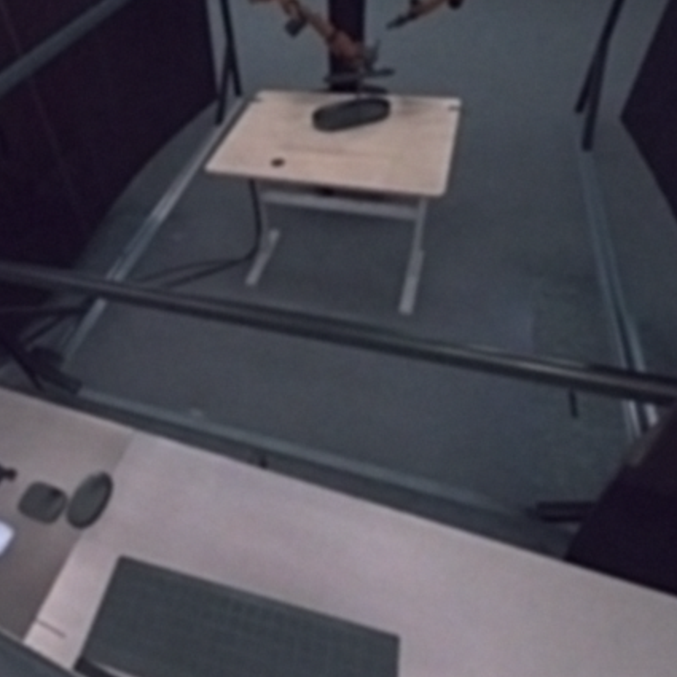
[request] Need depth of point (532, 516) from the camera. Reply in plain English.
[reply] Looking through the camera, point (532, 516) is about 5.3 feet away.
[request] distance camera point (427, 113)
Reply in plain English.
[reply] Point (427, 113) sits 5.9 feet from the camera.
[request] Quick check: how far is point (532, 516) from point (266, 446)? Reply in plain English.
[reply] The vector from point (532, 516) to point (266, 446) has a length of 2.6 feet.
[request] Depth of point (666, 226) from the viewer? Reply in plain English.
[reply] The camera depth at point (666, 226) is 7.8 feet.
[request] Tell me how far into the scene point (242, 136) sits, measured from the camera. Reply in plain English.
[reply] From where the picture was taken, point (242, 136) is about 5.8 feet away.
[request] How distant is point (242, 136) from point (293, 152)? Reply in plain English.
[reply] Measured point to point, point (293, 152) and point (242, 136) are 0.8 feet apart.
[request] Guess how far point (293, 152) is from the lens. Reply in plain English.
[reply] The depth of point (293, 152) is 5.5 feet.
